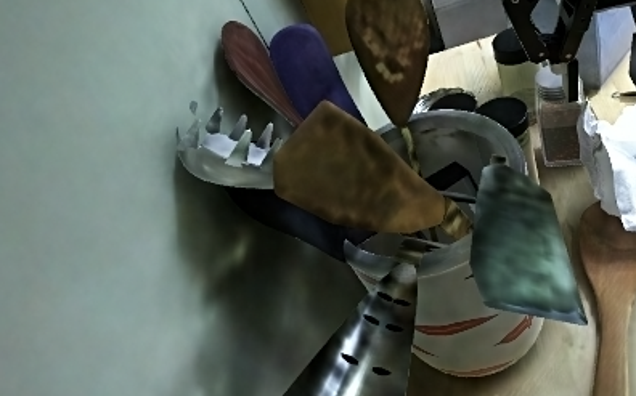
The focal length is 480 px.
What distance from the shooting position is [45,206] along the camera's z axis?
0.157 meters

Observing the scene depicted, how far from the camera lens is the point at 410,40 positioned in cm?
32.1

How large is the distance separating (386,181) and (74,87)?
131 mm

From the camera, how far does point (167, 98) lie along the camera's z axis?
0.220m

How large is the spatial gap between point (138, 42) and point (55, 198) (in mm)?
83

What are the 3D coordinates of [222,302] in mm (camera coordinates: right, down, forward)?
(-41, 47, 225)

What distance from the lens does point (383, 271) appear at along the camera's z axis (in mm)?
281

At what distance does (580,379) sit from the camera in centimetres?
35.0

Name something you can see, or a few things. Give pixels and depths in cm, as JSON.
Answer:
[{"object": "turner", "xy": [543, 282], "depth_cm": 17.4}, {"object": "slotted metal utensil", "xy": [349, 383], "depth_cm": 18.3}, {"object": "wooden spoon", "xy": [609, 246], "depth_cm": 39.5}, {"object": "wooden spatula", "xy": [328, 141], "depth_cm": 20.3}]

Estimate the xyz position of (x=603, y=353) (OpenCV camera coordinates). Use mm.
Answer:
(218, 119, 346)

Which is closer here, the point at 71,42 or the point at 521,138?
the point at 71,42

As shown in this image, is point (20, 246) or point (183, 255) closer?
point (20, 246)

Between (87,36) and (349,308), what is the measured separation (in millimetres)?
252

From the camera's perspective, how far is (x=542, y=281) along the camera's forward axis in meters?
0.175

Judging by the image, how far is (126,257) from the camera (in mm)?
180

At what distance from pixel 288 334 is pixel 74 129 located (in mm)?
155

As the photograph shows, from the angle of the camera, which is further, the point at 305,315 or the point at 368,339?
the point at 305,315

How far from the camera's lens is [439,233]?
17.51 inches
